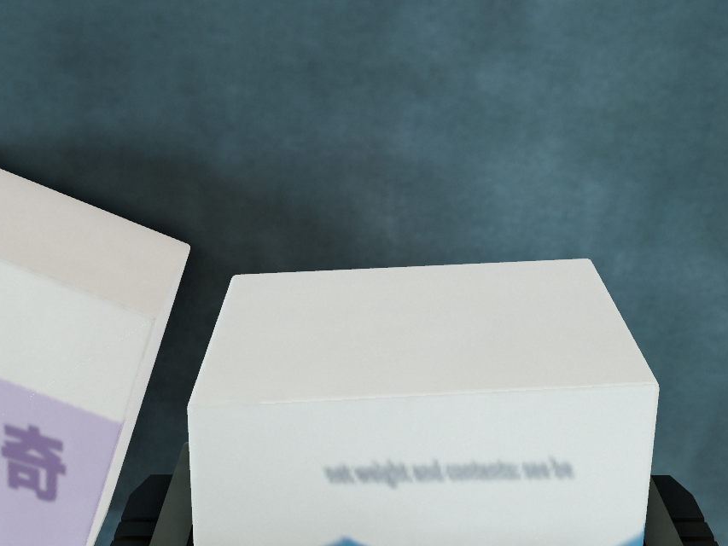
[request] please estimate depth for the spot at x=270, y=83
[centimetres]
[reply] Maybe 19.9 centimetres.
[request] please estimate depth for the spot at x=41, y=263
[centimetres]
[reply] Maybe 18.0 centimetres.
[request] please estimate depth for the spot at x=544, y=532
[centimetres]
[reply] Maybe 11.5 centimetres.
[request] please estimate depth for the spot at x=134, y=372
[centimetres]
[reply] Maybe 18.5 centimetres.
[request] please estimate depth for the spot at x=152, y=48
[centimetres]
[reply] Maybe 19.6 centimetres.
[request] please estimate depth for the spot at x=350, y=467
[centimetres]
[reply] Maybe 11.1 centimetres.
